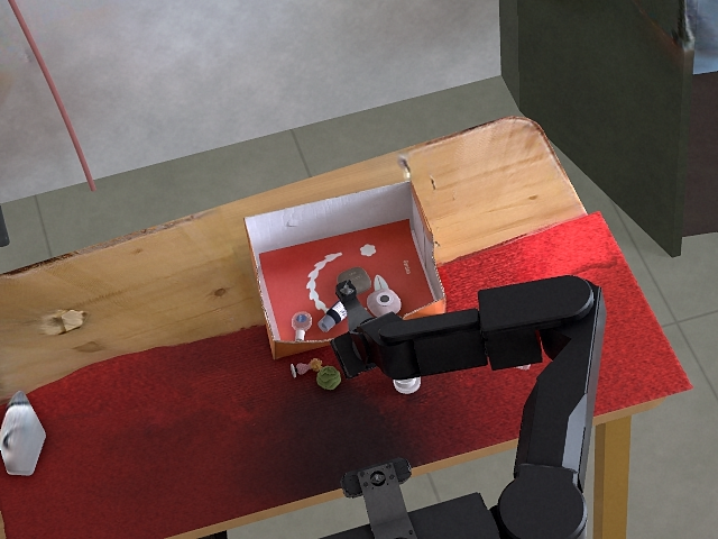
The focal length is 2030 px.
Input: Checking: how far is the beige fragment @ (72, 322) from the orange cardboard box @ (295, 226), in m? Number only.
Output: 0.40
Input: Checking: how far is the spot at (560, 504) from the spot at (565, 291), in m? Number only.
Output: 0.36
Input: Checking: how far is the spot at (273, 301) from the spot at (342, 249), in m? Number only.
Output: 0.15
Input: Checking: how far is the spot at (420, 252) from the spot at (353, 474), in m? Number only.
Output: 0.77
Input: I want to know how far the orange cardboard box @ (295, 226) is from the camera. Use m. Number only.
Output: 3.37
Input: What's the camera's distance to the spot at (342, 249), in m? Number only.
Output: 3.41
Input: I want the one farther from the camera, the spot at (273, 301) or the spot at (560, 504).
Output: spot at (273, 301)
